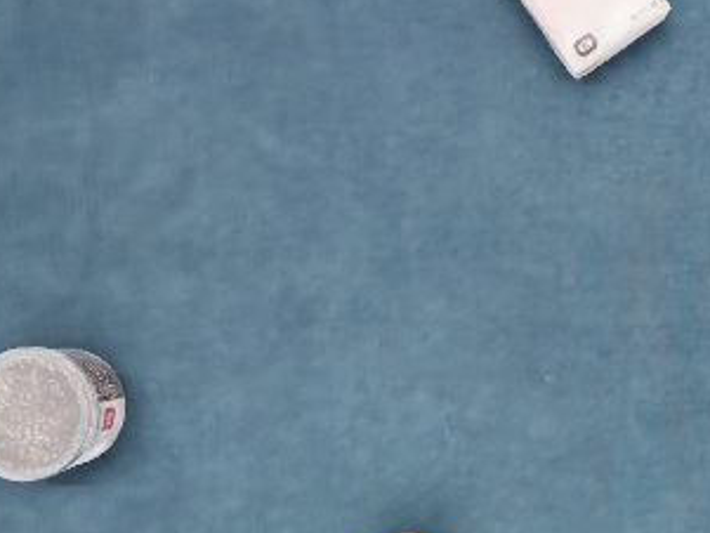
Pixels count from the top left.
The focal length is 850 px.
[request] From this vantage point, how far off is the small box at pixel (614, 3)?
[A] 122 mm
[B] 216 mm
[C] 381 mm
[D] 674 mm
[reply] C
[request] quick check: the spot at pixel (213, 246) or the spot at pixel (614, 3) closer to cam?
[A] the spot at pixel (213, 246)
[B] the spot at pixel (614, 3)
[reply] B
[request] Quick check: how far is the small box at pixel (614, 3) from the spot at pixel (255, 324)?
[A] 125 mm
[B] 37 mm
[C] 232 mm
[D] 68 mm
[reply] C
